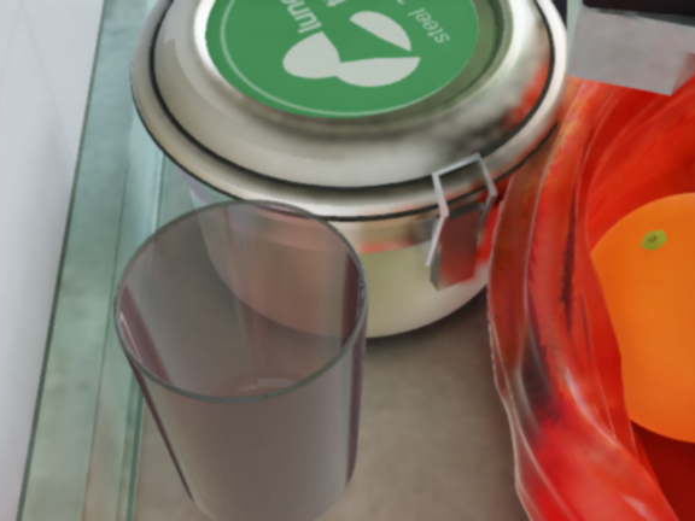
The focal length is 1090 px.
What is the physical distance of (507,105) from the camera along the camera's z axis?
12.41 inches

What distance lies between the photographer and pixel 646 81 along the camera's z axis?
0.241m

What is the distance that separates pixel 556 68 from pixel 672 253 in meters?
0.070

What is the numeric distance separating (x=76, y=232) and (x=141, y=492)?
8.7cm

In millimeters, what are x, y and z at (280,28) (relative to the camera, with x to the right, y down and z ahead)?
(-21, -72, 338)

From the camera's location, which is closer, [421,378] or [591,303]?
[591,303]

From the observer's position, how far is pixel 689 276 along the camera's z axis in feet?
0.981

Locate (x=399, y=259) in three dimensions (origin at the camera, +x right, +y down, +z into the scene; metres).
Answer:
(0.016, 0.000, 0.336)

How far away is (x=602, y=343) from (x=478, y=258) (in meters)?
0.069

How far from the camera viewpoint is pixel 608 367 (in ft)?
0.990

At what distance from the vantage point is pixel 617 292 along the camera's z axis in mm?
312

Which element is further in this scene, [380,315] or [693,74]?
[380,315]

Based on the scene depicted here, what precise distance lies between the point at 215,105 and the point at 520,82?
3.52 inches

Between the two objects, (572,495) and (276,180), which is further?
(276,180)

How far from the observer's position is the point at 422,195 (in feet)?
0.993

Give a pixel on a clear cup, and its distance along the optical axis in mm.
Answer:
[252, 327], 341 mm

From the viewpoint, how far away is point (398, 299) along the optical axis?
1.162ft

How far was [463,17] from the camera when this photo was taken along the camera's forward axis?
34.0cm
